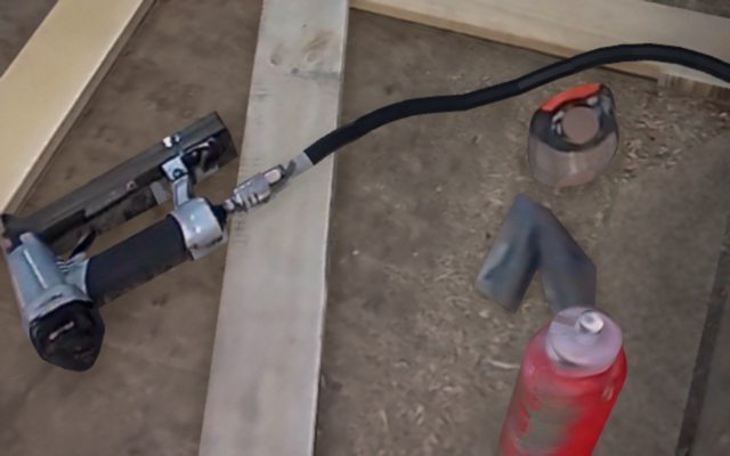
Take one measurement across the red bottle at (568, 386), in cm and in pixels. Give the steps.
Physical size ≈ 6.0 cm
Endpoints: (519, 372), (615, 401)
Size in pixels = √((615 − 519)² + (401 − 372)²) = 100 px
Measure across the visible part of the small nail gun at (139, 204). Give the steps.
Physical size ≈ 22.3 cm
Endpoints: (20, 313), (226, 126)
Size in pixels = √((226 − 20)² + (313 − 126)²) = 278 px
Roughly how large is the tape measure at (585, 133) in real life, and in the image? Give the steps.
Physical size ≈ 7.6 cm
Endpoints: (528, 145), (619, 127)
Size in pixels = √((619 − 528)² + (145 − 127)²) = 93 px
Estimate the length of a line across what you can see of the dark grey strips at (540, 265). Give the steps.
Physical size ≈ 8.8 cm
Endpoints: (493, 243), (595, 291)
Size in pixels = √((595 − 493)² + (291 − 243)²) = 113 px
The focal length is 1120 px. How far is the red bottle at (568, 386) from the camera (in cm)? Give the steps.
Distance from the camera = focal length × physical size / size in pixels = 1120 × 6.0 / 100 = 67.2 cm
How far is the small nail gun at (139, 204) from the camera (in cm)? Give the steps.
Distance from the camera = focal length × physical size / size in pixels = 1120 × 22.3 / 278 = 89.8 cm
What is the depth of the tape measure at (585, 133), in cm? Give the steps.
Distance from the camera = focal length × physical size / size in pixels = 1120 × 7.6 / 93 = 91.5 cm
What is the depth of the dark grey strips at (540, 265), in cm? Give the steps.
Distance from the camera = focal length × physical size / size in pixels = 1120 × 8.8 / 113 = 87.2 cm
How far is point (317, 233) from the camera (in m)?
0.887
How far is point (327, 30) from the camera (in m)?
1.015
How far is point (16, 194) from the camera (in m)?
0.932
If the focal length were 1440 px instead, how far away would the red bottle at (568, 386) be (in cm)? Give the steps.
Distance from the camera = focal length × physical size / size in pixels = 1440 × 6.0 / 100 = 86.4 cm
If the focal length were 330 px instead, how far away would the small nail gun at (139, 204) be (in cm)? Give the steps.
Distance from the camera = focal length × physical size / size in pixels = 330 × 22.3 / 278 = 26.5 cm
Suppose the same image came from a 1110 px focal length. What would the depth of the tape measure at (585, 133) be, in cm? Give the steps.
Distance from the camera = focal length × physical size / size in pixels = 1110 × 7.6 / 93 = 90.7 cm
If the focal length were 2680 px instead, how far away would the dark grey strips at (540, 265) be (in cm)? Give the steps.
Distance from the camera = focal length × physical size / size in pixels = 2680 × 8.8 / 113 = 208.7 cm
